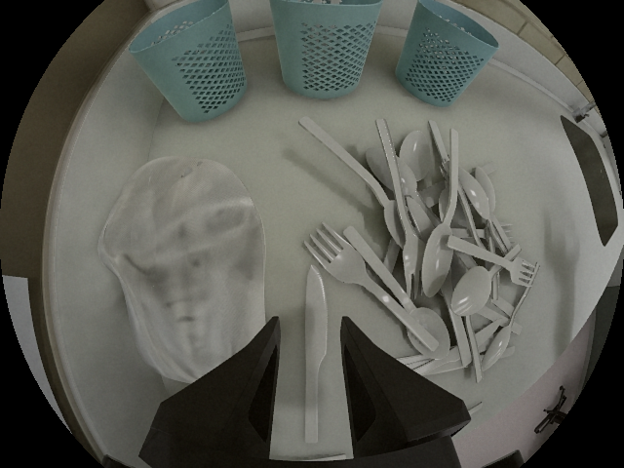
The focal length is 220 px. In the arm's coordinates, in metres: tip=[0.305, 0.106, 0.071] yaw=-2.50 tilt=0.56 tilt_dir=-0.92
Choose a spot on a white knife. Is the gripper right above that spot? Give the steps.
White knife: at (316, 305)
Where the gripper would land: (310, 310)
Offset right in the image: about 0.004 m
Offset up in the image: about 0.004 m
Image right, in the arm's axes = (cos(yaw), sin(yaw)) = (cos(-2.50), sin(-2.50)) = (-0.801, -0.598)
Image up, in the arm's axes = (-sin(yaw), cos(yaw)) = (0.598, -0.801)
Move = offset right * image right + offset up * image up = 0.004 * (-0.801, -0.598) + 0.004 * (0.598, -0.801) = (-0.001, -0.006) m
Goal = tip + move = (0.305, 0.106) + (-0.001, -0.006) = (0.304, 0.100) m
Length of the move = sqrt((-0.001)^2 + (-0.006)^2) = 0.006 m
Lined up (within 0.02 m)? 0.006 < 0.02, so yes
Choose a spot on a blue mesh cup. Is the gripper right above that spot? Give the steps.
Blue mesh cup: at (350, 33)
Where the gripper would land: (310, 310)
Offset right in the image: about 0.029 m
Offset up in the image: about 0.194 m
Image right, in the arm's axes = (cos(yaw), sin(yaw)) = (cos(-2.50), sin(-2.50)) = (-0.801, -0.598)
Image up, in the arm's axes = (-sin(yaw), cos(yaw)) = (0.598, -0.801)
Move = offset right * image right + offset up * image up = 0.029 * (-0.801, -0.598) + 0.194 * (0.598, -0.801) = (0.093, -0.173) m
Goal = tip + move = (0.305, 0.106) + (0.093, -0.173) = (0.398, -0.067) m
Length of the move = sqrt(0.093^2 + (-0.173)^2) = 0.196 m
Lined up (within 0.02 m)? 0.196 >= 0.02, so no
